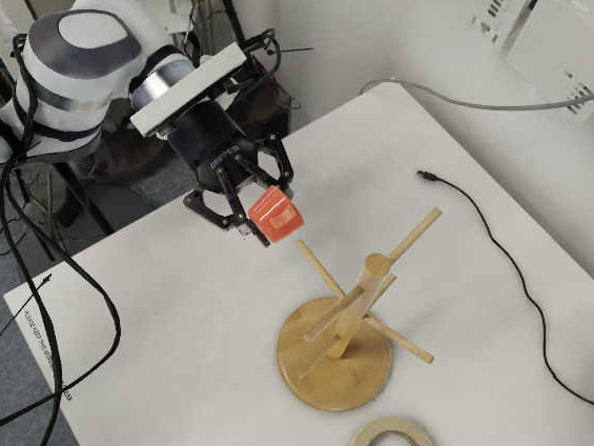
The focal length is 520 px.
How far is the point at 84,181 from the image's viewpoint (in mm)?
1696

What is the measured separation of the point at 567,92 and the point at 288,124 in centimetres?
88.6

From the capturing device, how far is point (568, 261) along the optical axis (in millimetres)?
836

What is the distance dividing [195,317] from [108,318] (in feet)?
0.408

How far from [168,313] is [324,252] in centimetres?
25.4

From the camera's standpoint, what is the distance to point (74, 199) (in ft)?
5.185

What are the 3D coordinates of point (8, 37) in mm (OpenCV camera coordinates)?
(-627, -404, 1140)

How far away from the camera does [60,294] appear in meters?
0.775

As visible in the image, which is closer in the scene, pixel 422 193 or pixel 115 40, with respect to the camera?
pixel 115 40

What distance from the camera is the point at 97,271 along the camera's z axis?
0.793m

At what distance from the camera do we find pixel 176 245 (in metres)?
0.817

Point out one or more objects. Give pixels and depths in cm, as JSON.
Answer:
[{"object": "red cup", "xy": [287, 220], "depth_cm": 54.1}, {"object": "masking tape", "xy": [422, 444], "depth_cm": 68.1}, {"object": "black cable", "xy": [420, 171], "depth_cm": 89.2}, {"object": "wooden mug tree", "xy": [352, 355], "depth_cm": 74.0}]

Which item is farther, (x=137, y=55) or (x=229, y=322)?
(x=229, y=322)

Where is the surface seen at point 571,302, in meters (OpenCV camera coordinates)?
(0.430, 0.125, 0.805)

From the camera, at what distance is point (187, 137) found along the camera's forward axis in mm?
581

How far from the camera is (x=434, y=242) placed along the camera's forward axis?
840 millimetres

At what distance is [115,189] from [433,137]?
43.12 inches

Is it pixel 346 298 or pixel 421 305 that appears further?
pixel 421 305
